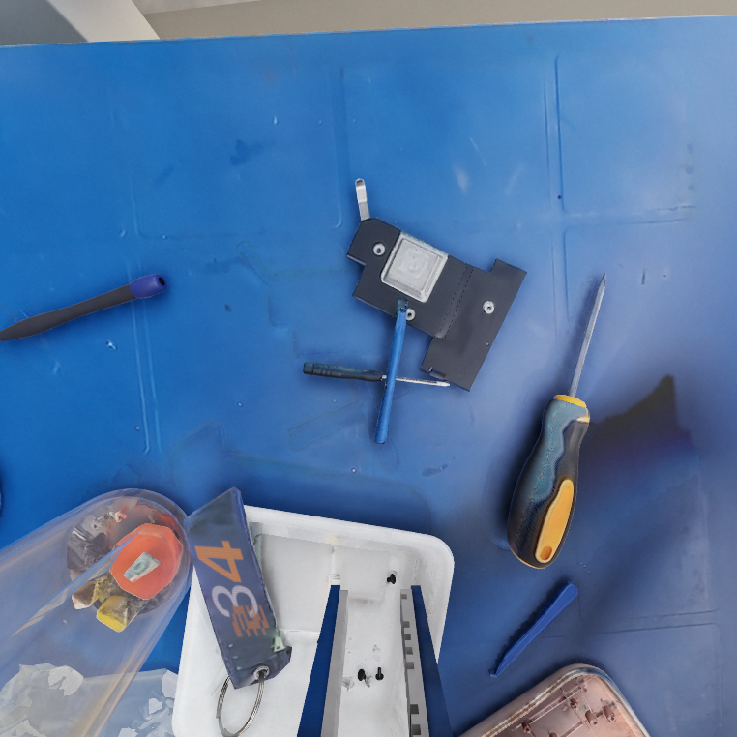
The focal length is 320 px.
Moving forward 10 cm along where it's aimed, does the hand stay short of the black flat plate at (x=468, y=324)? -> No.
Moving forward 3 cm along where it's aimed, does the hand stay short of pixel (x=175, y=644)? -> Yes.
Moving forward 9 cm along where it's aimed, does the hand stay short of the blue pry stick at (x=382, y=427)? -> No.
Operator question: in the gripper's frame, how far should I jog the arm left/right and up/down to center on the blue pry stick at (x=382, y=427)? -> 0.3 cm to the right, 4.5 cm up.
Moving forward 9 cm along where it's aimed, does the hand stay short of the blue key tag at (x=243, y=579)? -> No.
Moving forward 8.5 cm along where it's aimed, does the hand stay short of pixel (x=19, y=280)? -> No.
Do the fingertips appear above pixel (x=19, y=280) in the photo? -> No.
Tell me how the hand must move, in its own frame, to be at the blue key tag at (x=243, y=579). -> 6.7 cm to the left, 2.9 cm down, 4.1 cm forward.
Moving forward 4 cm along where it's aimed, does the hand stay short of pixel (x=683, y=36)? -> Yes.
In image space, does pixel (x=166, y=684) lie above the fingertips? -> No.
